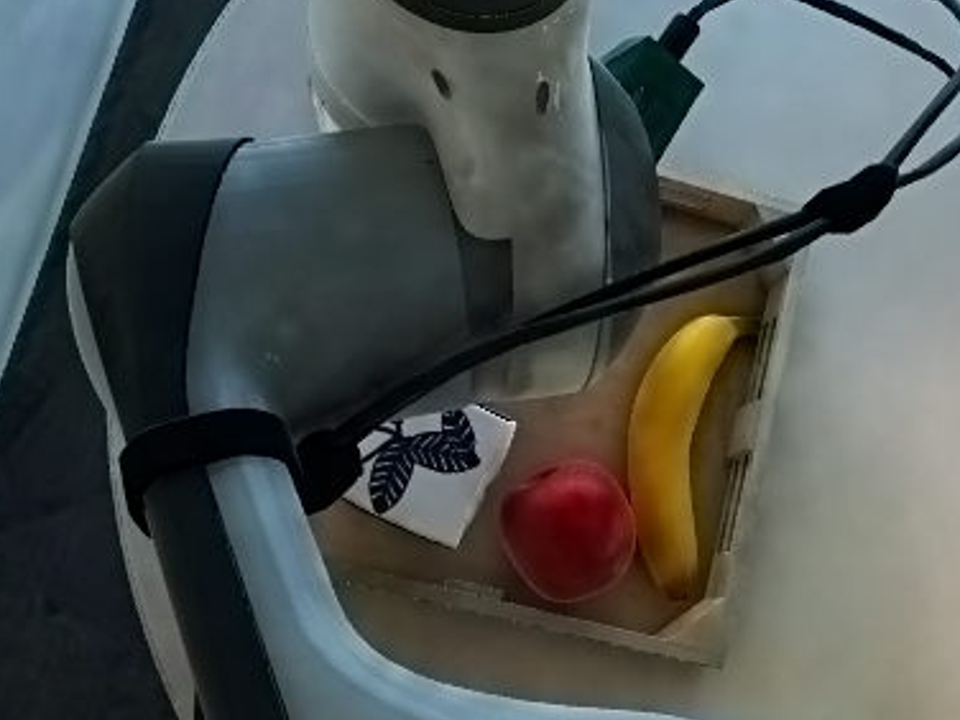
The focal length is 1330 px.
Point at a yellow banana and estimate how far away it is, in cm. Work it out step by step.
Location: (660, 532)
Opposite edges: (647, 563), (710, 317)
Size in the image = √((710 - 647)² + (563 - 317)²) = 254 px
Physical size ≈ 15.2 cm
Distance from the camera = focal length · physical size / size in the image = 1330 · 15.2 / 254 = 79.6 cm
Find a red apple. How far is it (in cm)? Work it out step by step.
Location: (570, 555)
Opposite edges: (540, 472), (599, 590)
Size in the image = √((599 - 540)² + (590 - 472)²) = 132 px
Physical size ≈ 7.7 cm
Distance from the camera = focal length · physical size / size in the image = 1330 · 7.7 / 132 = 77.6 cm
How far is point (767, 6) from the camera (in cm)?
91.9
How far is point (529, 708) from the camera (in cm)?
31.1
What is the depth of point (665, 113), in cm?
58.0
